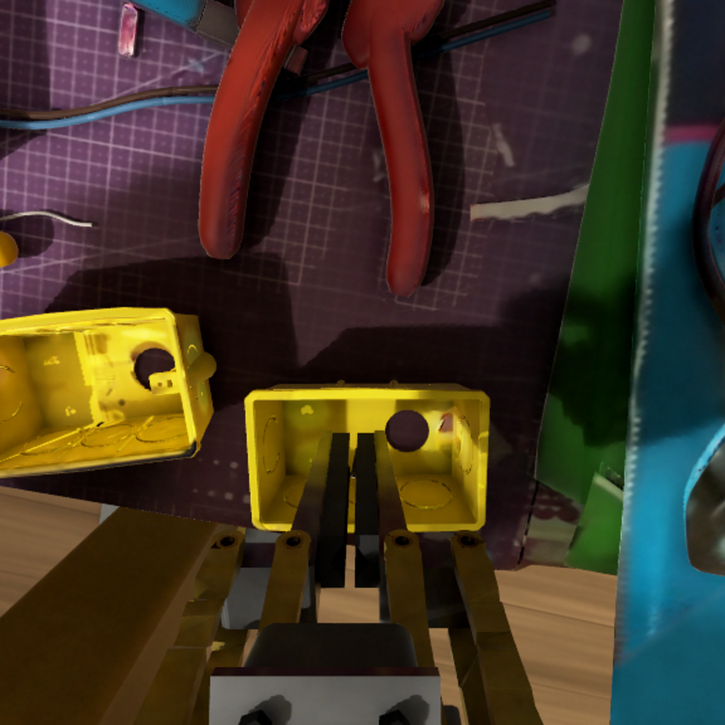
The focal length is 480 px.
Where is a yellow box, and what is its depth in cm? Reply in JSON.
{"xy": [77, 365], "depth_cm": 24.5}
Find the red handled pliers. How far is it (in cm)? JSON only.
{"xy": [398, 29], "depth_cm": 19.5}
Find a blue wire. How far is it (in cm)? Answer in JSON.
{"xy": [178, 101], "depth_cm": 22.1}
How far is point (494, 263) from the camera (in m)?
0.237
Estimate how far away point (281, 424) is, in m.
0.247
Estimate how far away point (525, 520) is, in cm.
26.2
